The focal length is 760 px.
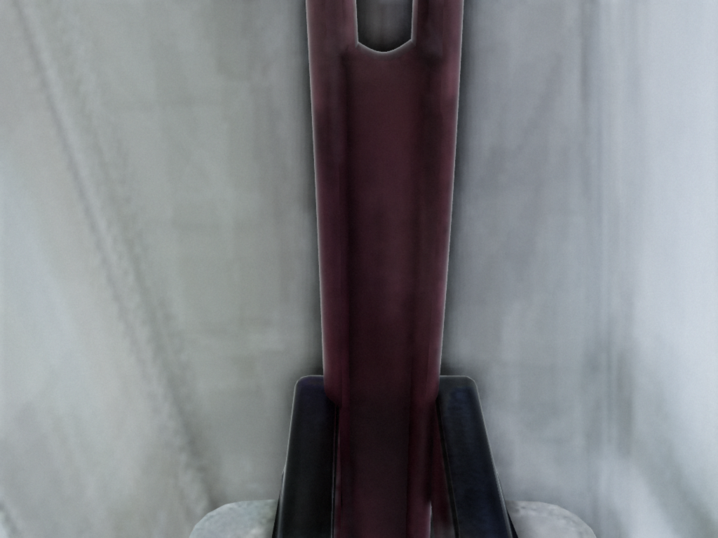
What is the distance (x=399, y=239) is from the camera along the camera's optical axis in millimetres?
107

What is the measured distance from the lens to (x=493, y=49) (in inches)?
4.15

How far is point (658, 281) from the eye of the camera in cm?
10.7

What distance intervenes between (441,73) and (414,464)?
6.4cm

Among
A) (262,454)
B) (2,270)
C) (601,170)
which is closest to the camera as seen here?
(2,270)

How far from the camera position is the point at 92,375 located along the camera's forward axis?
4.30 inches

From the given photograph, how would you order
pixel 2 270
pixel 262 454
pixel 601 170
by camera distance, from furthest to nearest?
pixel 262 454 > pixel 601 170 > pixel 2 270

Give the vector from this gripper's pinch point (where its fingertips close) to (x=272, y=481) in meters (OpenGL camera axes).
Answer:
(-0.020, -0.014, -0.013)

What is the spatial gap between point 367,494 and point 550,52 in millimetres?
76

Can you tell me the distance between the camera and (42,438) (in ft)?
0.31

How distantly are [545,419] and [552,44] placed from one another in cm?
6.6

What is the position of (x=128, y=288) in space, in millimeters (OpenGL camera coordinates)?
(-37, -3, -121)

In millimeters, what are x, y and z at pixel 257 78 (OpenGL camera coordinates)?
(-14, 27, -108)

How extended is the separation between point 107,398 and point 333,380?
3.4 centimetres

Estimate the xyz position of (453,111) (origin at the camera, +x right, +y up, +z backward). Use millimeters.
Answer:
(12, 20, -97)

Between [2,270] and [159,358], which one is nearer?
[2,270]

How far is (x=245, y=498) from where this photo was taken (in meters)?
0.14

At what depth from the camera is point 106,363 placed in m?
0.11

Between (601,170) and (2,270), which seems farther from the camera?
(601,170)

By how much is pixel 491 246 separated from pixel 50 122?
67 millimetres

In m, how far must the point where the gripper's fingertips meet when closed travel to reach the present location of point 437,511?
0.02

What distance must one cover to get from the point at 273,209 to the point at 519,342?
4.7cm

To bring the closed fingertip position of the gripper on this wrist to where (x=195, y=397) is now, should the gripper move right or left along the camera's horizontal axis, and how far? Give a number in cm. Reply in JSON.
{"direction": "left", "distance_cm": 3.3}

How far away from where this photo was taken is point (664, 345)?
10.8 cm

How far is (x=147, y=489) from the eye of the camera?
0.12 meters

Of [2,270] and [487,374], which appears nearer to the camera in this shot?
[2,270]
